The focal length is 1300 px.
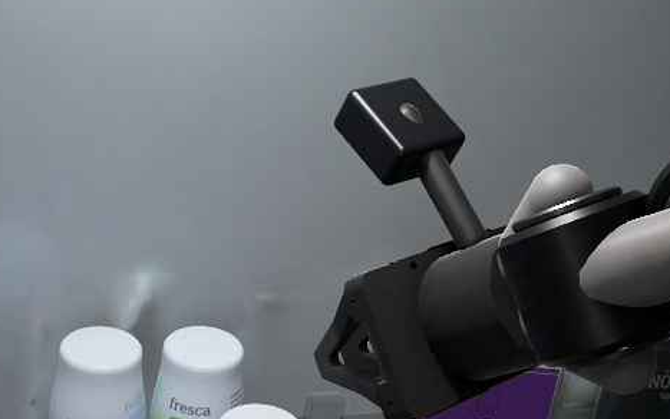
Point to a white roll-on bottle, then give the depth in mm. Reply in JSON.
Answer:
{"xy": [185, 383], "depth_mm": 720}

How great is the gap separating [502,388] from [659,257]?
15.74 inches

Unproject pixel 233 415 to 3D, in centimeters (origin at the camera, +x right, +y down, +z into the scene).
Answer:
(-5.3, 10.8, 67.6)

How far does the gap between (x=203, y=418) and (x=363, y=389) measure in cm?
15.4

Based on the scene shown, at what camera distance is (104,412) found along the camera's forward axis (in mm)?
710

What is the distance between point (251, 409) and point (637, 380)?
269 mm

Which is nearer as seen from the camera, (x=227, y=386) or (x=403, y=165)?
(x=403, y=165)

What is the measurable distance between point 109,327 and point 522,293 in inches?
13.25

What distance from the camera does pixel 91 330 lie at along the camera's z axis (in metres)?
0.733

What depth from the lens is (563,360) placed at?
1.506ft

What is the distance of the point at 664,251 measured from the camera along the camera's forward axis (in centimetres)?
43.3

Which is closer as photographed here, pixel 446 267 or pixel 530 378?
pixel 446 267

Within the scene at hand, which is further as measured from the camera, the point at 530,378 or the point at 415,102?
the point at 530,378

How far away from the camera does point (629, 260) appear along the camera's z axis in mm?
440

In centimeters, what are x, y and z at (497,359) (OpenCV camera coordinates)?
(6.7, 6.2, 53.4)

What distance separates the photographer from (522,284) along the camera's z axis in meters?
0.465

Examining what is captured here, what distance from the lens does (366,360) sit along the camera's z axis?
63.8 cm

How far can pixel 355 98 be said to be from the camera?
0.564 m
